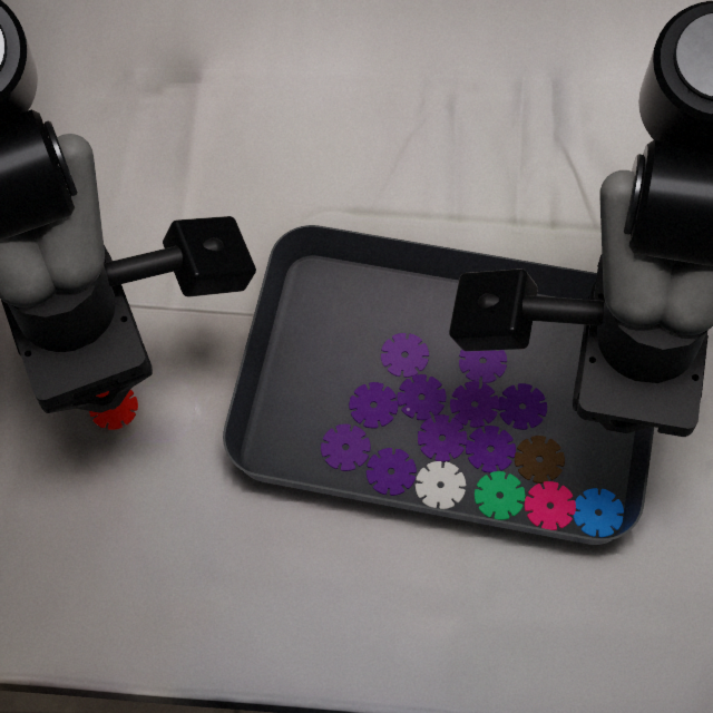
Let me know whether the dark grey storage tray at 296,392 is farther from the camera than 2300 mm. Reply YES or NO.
NO

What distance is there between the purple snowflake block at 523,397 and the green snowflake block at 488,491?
71 mm

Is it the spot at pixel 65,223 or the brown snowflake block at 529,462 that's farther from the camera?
the brown snowflake block at 529,462

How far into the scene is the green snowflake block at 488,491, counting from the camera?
915 mm

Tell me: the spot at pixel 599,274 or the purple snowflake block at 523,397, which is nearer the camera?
the spot at pixel 599,274

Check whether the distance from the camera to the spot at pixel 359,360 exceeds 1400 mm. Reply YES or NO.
NO

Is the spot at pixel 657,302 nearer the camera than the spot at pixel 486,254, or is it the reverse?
the spot at pixel 657,302

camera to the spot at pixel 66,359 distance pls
797 mm

